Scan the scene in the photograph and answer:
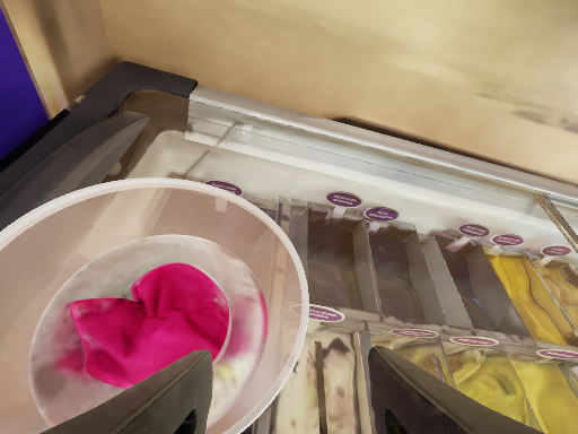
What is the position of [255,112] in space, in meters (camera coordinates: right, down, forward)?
(-0.056, -0.175, 0.459)

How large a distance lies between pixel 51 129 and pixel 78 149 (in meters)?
0.087

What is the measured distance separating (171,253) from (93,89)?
29.1cm

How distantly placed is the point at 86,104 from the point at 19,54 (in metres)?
0.071

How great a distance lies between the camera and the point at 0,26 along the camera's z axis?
276 millimetres

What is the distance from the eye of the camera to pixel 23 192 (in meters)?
0.216

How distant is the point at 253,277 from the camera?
255mm

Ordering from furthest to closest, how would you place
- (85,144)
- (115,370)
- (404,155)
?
(404,155) → (85,144) → (115,370)

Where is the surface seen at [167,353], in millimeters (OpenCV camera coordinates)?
(-81, 91, 184)

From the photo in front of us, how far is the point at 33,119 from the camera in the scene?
1.109 feet

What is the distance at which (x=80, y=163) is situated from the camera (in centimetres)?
25.4

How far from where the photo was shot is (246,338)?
0.717ft

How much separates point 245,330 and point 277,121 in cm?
35.1

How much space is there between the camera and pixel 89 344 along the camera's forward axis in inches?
7.17

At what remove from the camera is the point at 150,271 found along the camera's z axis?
0.716ft

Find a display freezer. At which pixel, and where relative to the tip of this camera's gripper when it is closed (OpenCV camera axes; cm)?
(20, 163), offset (-26.5, -9.6, 19.2)

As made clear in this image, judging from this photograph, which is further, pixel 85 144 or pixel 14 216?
pixel 85 144

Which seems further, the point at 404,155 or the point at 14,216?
the point at 404,155
